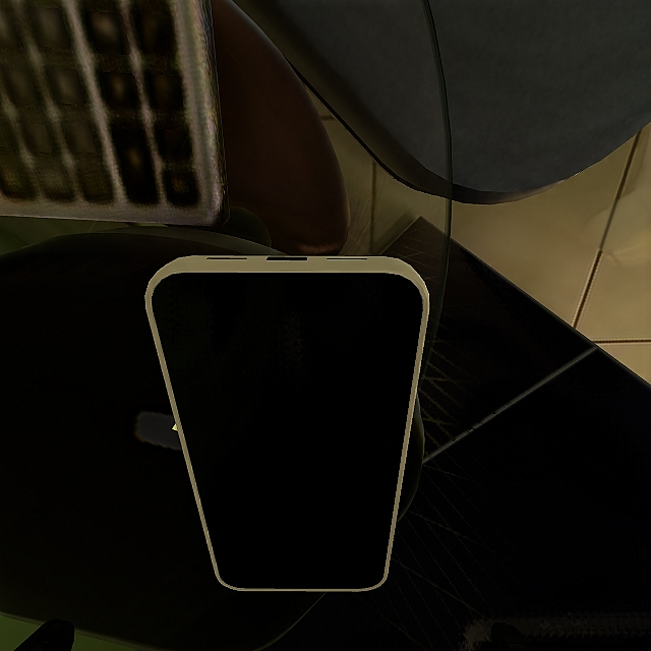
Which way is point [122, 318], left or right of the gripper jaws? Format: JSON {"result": "left"}
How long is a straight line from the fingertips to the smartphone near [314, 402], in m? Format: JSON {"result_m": 0.051}
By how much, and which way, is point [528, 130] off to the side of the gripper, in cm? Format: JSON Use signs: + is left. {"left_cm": -18.8}
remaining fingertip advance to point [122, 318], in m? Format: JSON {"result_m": 0.046}
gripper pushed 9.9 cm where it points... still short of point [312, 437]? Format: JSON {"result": false}
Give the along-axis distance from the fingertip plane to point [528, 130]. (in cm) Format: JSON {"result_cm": 26.9}
